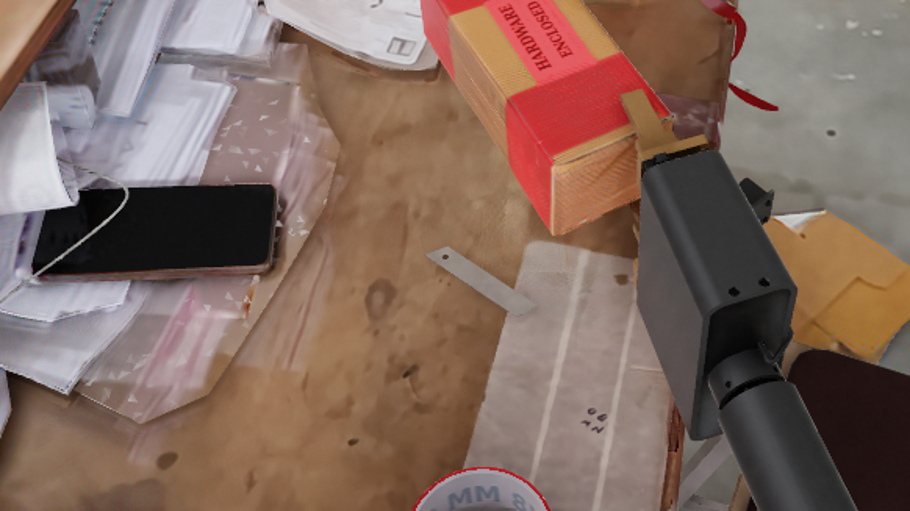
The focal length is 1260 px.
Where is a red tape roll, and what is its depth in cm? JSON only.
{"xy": [497, 497], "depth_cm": 79.4}
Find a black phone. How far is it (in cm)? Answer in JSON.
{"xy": [214, 221], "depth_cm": 95.3}
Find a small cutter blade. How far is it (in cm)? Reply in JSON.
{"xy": [465, 272], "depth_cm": 94.3}
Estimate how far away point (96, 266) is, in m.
0.919
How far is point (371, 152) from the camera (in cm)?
103.4
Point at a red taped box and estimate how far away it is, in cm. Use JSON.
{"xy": [483, 24], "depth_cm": 75.6}
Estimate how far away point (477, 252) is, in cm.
95.9
